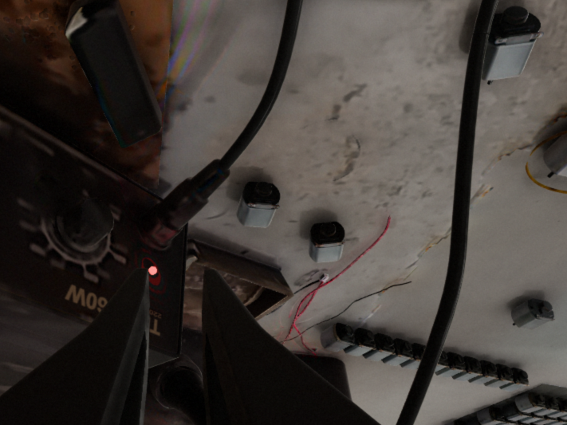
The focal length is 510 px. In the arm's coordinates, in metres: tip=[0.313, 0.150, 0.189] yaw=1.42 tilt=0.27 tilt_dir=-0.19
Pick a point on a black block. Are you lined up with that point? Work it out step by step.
Black block: at (125, 96)
Where the gripper would land: (181, 19)
Offset right in the picture: about -0.021 m
Offset up in the picture: about -0.020 m
Picture right, in the arm's axes = (cos(yaw), sin(yaw)) = (cos(1.42), sin(1.42)) = (0.150, 0.989)
Picture up, in the arm's axes = (-sin(yaw), cos(yaw)) = (-0.989, 0.150)
Move = offset right * picture right + offset up * picture up = -0.021 * (0.150, 0.989) + (-0.020) * (-0.989, 0.150) = (0.017, -0.024) m
Goal = tip + move = (0.313, 0.150) + (0.017, -0.024) = (0.330, 0.126) m
Distance to move = sqrt(0.017^2 + (-0.024)^2) = 0.029 m
Lined up (within 0.02 m)? 0.029 >= 0.02, so no
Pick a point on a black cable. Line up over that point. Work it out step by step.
Black cable: at (459, 212)
Where the gripper would land: (181, 19)
Offset right in the picture: about 0.097 m
Offset up in the picture: about -0.023 m
Picture right, in the arm's axes = (cos(yaw), sin(yaw)) = (cos(1.42), sin(1.42)) = (0.150, 0.989)
Picture up, in the arm's axes = (-sin(yaw), cos(yaw)) = (-0.989, 0.150)
Move = offset right * picture right + offset up * picture up = 0.097 * (0.150, 0.989) + (-0.023) * (-0.989, 0.150) = (0.037, 0.092) m
Goal = tip + move = (0.313, 0.150) + (0.037, 0.092) = (0.350, 0.242) m
Distance to move = sqrt(0.037^2 + 0.092^2) = 0.099 m
Lined up already (within 0.02 m)? 0.099 >= 0.02, so no
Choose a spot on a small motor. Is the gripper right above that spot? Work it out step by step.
Small motor: at (324, 242)
Where the gripper would land: (181, 19)
Offset right in the picture: about 0.080 m
Offset up in the picture: about -0.112 m
Picture right, in the arm's axes = (cos(yaw), sin(yaw)) = (cos(1.42), sin(1.42)) = (0.150, 0.989)
Picture up, in the arm's axes = (-sin(yaw), cos(yaw)) = (-0.989, 0.150)
Move = offset right * picture right + offset up * picture up = 0.080 * (0.150, 0.989) + (-0.112) * (-0.989, 0.150) = (0.123, 0.062) m
Goal = tip + move = (0.313, 0.150) + (0.123, 0.062) = (0.436, 0.212) m
Distance to move = sqrt(0.123^2 + 0.062^2) = 0.138 m
Lined up (within 0.02 m)? 0.138 >= 0.02, so no
